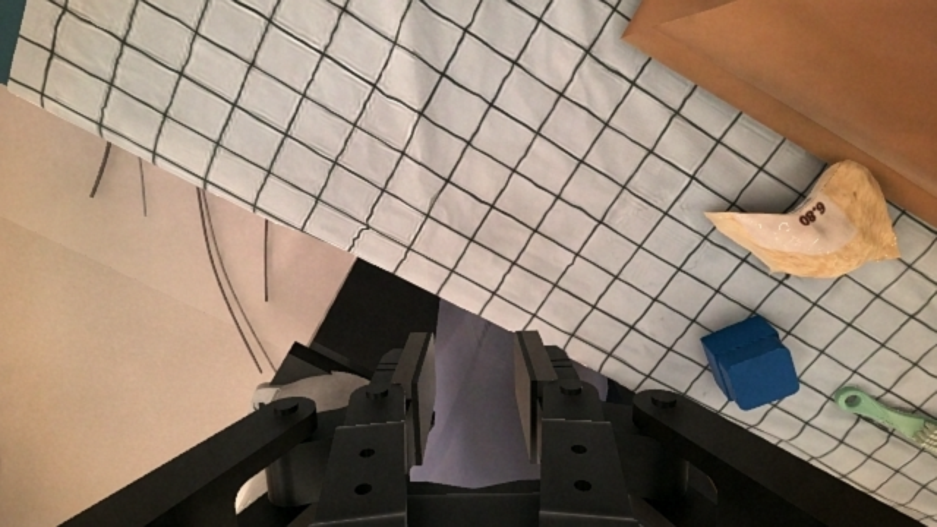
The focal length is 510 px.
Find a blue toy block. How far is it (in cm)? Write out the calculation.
Pixel: (754, 362)
Endpoints: (736, 323), (766, 403)
Apparent size = sqrt((766 - 736)^2 + (403 - 323)^2) = 85 px
Real size ≈ 8.0 cm
Depth = focal length * real size / apparent size = 510 * 8.0 / 85 = 48.0 cm
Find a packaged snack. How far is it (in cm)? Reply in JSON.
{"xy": [797, 240], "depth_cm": 43.2}
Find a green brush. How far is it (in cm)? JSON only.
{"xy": [906, 420], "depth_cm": 54.6}
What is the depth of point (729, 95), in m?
0.413
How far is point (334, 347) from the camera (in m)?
0.537
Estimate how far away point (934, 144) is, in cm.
25.7
